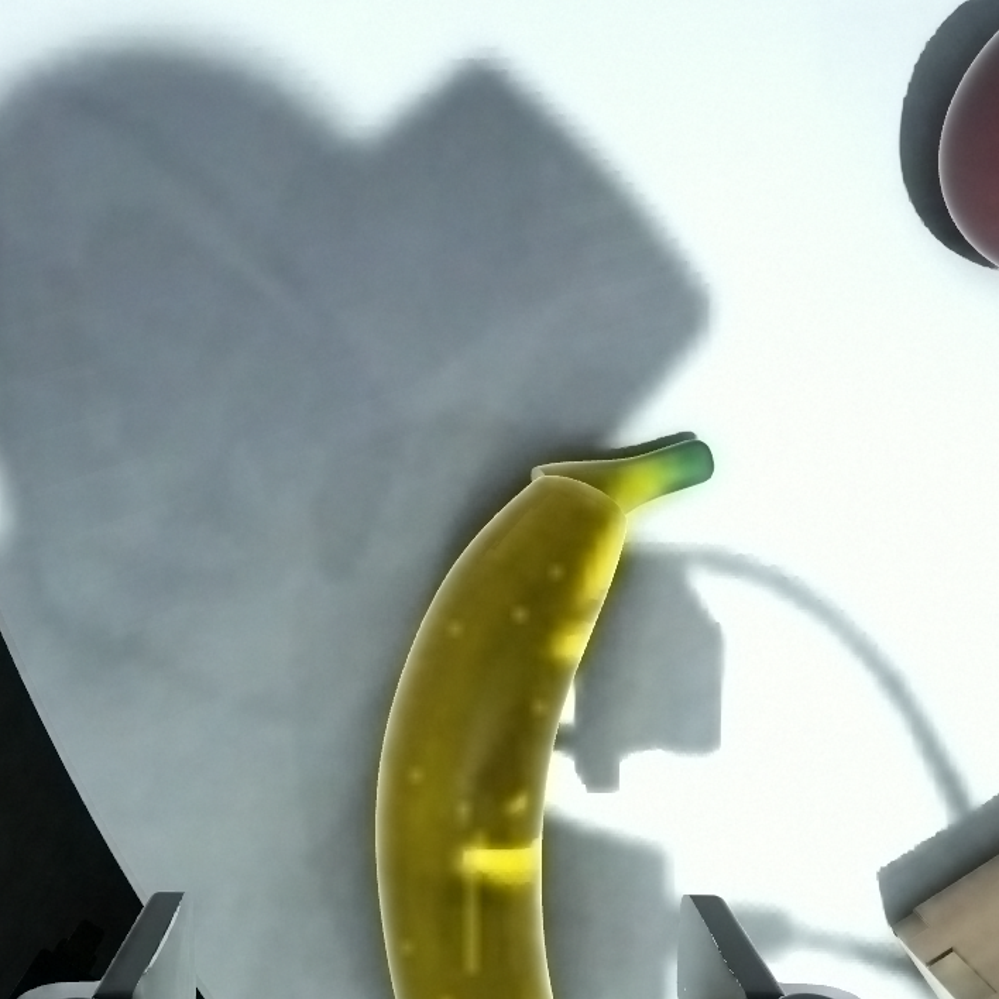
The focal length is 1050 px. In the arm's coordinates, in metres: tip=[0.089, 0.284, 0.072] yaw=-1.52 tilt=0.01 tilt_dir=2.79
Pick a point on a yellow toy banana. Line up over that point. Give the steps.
Yellow toy banana: at (445, 782)
Where the gripper would land: (435, 886)
Offset right in the image ≈ 0.002 m
Offset up in the image ≈ 0.022 m
Image right, in the arm's axes = (cos(yaw), sin(yaw)) = (cos(-1.52), sin(-1.52)) = (0.051, -0.999)
Image up, in the arm's axes = (-sin(yaw), cos(yaw)) = (0.999, 0.051)
Move = offset right · image right + offset up · image up = 0.002 · (0.051, -0.999) + 0.022 · (0.999, 0.051) = (0.022, -0.001) m
Goal = tip + move = (0.089, 0.284) + (0.022, -0.001) = (0.111, 0.283) m
Distance to move = √(0.022² + (-0.001)²) = 0.022 m
Lined up already (within 0.02 m)? 0.022 ≥ 0.02, so no
